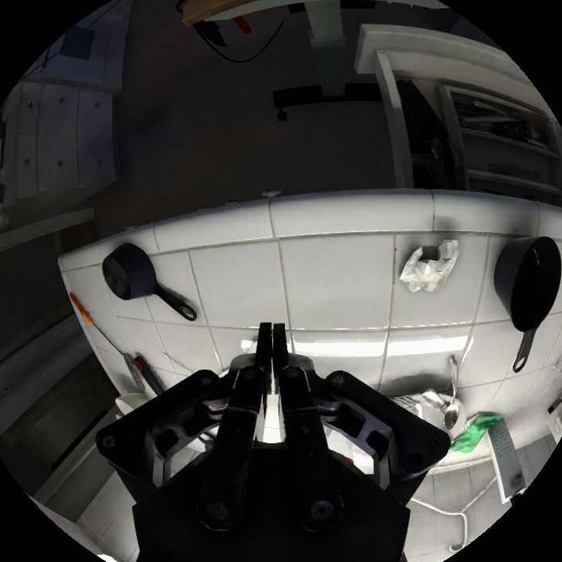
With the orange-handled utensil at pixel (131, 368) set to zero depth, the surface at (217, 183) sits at 76 centimetres.
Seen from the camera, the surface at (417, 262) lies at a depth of 18 centimetres.
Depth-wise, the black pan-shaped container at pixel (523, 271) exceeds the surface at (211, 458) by 9 centimetres.
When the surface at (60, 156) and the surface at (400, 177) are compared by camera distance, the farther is the surface at (60, 156).
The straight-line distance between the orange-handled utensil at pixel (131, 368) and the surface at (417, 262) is 54 centimetres.
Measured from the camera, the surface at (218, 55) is 82 centimetres away.
